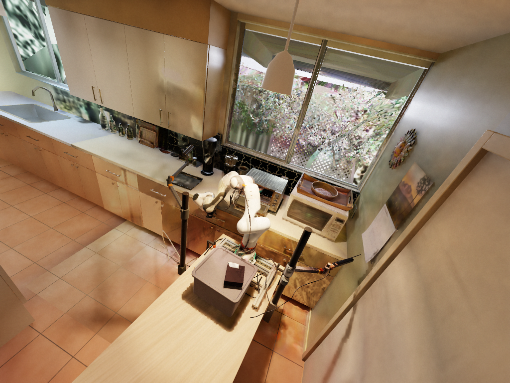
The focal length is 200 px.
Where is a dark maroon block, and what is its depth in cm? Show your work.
Position in the image: (237, 273)
Opposite edges: (232, 286), (237, 263)
Span in the image = sqrt((237 - 232)^2 + (286 - 263)^2) = 24 px
Actual span ≈ 14.0 cm
Depth = focal length * actual span / span in the image = 200 * 14.0 / 24 = 116.7 cm
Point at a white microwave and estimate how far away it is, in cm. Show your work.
Position in the image: (325, 224)
Opposite edges: (289, 197), (341, 228)
Span in the image = sqrt((341 - 289)^2 + (228 - 197)^2) = 61 px
Actual span ≈ 52.0 cm
Depth = focal length * actual span / span in the image = 200 * 52.0 / 61 = 170.5 cm
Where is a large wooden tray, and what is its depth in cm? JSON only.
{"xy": [340, 202], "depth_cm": 184.5}
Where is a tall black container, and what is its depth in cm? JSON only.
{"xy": [209, 146], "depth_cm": 215.3}
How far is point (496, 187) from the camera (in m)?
0.652
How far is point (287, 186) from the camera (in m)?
2.308
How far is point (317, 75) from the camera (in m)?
1.820
